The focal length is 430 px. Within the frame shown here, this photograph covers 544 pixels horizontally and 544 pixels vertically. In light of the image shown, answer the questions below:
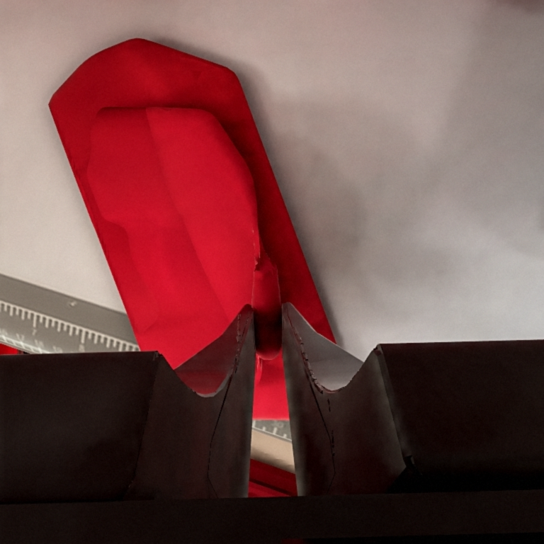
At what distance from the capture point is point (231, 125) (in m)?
0.157

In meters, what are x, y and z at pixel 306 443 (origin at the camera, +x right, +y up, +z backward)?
(0.007, -0.035, -0.089)

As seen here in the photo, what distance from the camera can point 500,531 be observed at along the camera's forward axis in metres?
0.026

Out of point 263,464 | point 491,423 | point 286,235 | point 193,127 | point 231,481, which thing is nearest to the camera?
point 491,423

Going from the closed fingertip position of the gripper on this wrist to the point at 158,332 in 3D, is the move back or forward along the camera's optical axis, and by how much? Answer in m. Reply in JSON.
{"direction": "forward", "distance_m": 0.036}

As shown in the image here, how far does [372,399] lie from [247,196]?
106 mm

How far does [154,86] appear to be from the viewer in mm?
160

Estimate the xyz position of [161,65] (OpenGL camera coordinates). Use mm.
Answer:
(-41, 75, -158)

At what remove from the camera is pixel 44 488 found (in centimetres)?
2.9

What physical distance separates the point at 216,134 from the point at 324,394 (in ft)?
0.324

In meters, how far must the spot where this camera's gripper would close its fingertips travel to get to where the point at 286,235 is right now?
0.031

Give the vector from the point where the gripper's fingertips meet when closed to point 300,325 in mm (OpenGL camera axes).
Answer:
(10, -5, 29)

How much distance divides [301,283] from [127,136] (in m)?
0.086

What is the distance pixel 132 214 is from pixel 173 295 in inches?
1.41

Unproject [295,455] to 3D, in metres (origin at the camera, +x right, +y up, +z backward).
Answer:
(0.006, -0.051, -0.119)

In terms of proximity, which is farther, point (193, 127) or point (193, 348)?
point (193, 348)

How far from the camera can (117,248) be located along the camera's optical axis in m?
0.176

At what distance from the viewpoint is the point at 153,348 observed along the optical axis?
18.3cm

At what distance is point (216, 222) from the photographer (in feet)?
0.497

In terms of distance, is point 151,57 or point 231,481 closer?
point 231,481

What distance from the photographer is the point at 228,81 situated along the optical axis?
155 mm

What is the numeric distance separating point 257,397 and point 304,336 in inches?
3.37

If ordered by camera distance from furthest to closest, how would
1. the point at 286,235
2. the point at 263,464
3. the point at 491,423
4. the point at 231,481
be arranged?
1. the point at 263,464
2. the point at 286,235
3. the point at 231,481
4. the point at 491,423

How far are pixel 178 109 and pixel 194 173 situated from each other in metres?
0.022

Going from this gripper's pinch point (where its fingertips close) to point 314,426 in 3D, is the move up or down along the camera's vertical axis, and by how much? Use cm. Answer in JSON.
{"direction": "down", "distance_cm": 1.7}

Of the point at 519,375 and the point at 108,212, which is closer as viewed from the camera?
the point at 519,375

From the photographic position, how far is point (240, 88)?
0.155 m
